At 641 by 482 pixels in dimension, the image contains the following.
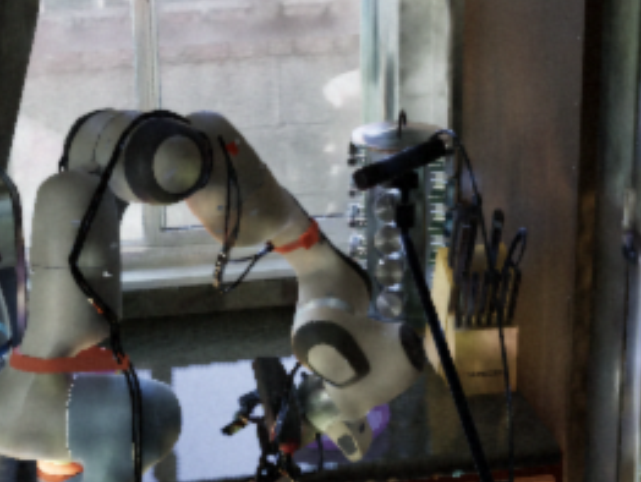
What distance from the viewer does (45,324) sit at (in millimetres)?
2236

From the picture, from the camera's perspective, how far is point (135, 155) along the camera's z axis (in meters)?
2.206

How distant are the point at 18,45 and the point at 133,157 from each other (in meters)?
0.910

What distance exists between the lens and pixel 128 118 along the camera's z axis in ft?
7.421

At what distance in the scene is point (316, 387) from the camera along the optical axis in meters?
2.549

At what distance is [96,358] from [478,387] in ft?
2.872

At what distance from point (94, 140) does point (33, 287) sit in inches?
7.56

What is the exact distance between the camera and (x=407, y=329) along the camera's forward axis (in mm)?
2512

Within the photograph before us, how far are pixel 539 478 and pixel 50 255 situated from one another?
0.964 m

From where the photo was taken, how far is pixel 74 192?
2216 mm

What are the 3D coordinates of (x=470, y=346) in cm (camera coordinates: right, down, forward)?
(23.3, 16.3, 292.4)

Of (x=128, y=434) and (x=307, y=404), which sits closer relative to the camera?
(x=128, y=434)

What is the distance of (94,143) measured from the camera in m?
2.273

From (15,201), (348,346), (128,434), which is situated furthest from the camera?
(15,201)

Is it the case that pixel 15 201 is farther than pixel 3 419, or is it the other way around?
pixel 15 201

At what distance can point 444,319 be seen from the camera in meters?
2.955

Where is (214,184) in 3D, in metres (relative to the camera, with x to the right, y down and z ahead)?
(-0.131, -0.069, 2.325)

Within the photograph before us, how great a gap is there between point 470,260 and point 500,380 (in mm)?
205

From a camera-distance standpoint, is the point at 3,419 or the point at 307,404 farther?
the point at 307,404

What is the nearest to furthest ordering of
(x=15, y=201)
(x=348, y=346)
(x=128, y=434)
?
(x=128, y=434), (x=348, y=346), (x=15, y=201)

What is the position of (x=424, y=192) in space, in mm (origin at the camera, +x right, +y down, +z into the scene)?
(171, -81, 3114)

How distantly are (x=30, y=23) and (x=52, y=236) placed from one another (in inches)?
35.92

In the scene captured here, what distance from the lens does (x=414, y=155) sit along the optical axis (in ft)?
8.255
